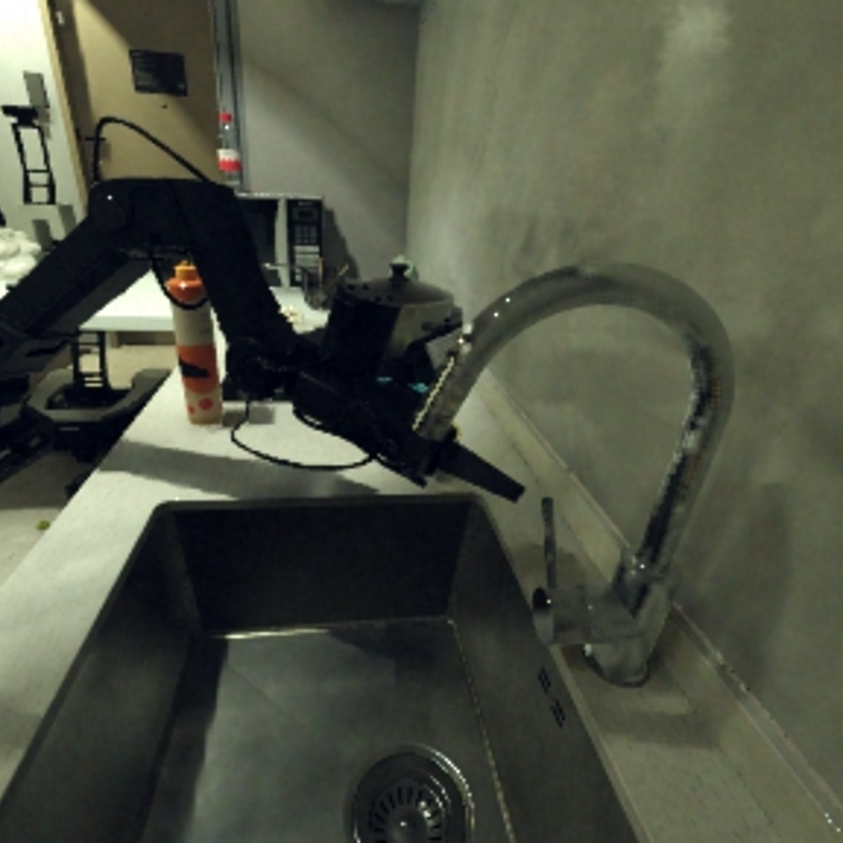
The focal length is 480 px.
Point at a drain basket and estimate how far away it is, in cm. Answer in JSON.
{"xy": [402, 826], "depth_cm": 50.3}
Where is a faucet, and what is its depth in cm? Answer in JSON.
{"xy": [554, 613], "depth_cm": 36.2}
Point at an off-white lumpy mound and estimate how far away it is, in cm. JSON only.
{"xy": [7, 250], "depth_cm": 150.7}
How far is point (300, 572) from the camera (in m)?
0.637
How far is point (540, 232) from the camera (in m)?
0.681
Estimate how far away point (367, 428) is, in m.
0.400
